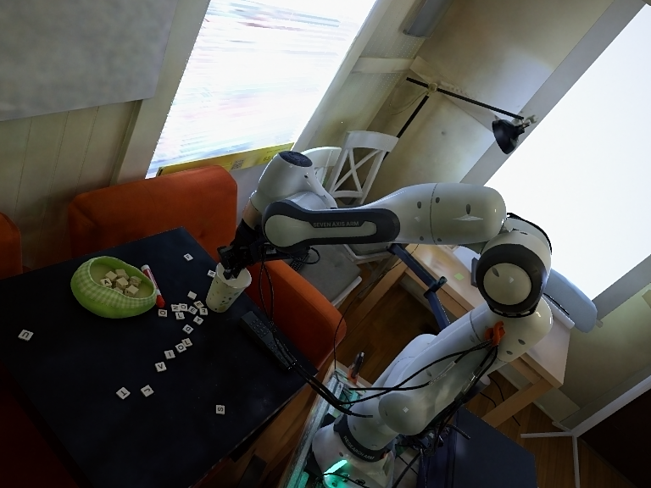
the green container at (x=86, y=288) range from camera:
95.5 centimetres.
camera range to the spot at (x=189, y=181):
152.7 centimetres.
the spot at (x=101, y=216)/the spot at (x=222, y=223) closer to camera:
The spot at (x=101, y=216).
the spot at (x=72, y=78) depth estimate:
100.4 centimetres.
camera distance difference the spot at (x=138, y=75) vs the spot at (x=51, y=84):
17.9 centimetres.
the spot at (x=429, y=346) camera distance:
88.8 centimetres.
